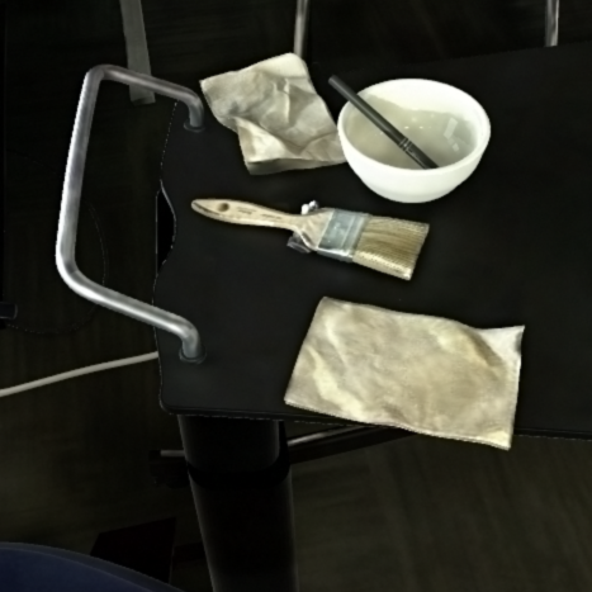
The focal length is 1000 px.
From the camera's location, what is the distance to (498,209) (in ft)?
2.932

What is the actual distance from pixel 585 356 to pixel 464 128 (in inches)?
9.74

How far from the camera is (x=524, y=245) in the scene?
864mm

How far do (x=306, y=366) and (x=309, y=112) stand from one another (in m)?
0.311

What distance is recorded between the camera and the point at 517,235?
87.2 cm

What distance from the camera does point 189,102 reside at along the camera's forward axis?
95.2cm

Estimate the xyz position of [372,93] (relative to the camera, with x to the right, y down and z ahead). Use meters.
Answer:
(0.070, -0.186, 0.909)

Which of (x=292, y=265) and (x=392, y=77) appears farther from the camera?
(x=392, y=77)

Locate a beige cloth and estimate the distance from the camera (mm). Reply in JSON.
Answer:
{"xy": [364, 355], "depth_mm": 781}

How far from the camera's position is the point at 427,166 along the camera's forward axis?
888 millimetres

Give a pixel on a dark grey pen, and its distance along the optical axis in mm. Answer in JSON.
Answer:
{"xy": [394, 132], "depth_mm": 888}

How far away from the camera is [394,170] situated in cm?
83.3

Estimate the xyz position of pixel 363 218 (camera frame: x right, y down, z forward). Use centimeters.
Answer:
(5.9, -6.8, 86.9)

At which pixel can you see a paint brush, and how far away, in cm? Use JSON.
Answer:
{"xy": [347, 238], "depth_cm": 85.2}

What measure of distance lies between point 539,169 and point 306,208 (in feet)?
0.743

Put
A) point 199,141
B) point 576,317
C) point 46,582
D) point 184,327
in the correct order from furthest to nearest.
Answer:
1. point 199,141
2. point 46,582
3. point 576,317
4. point 184,327

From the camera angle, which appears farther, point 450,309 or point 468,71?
point 468,71

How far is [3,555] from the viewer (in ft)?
2.958

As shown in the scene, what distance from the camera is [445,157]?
921 millimetres

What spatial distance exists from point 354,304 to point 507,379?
0.137 metres
